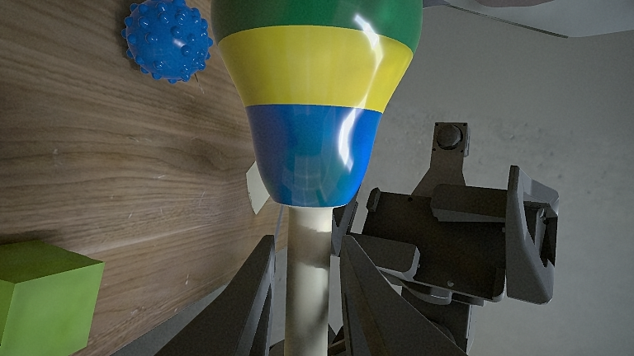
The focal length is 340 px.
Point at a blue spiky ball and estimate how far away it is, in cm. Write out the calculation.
Pixel: (153, 39)
Edge pixels: (127, 42), (212, 42)
Size in pixels = 212 - 127 = 85 px
True size ≈ 5.9 cm
Depth = focal length · true size / size in pixels = 340 · 5.9 / 85 = 23.6 cm
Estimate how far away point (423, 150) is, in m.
0.89
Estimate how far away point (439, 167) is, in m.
0.28
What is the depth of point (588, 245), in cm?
80.4
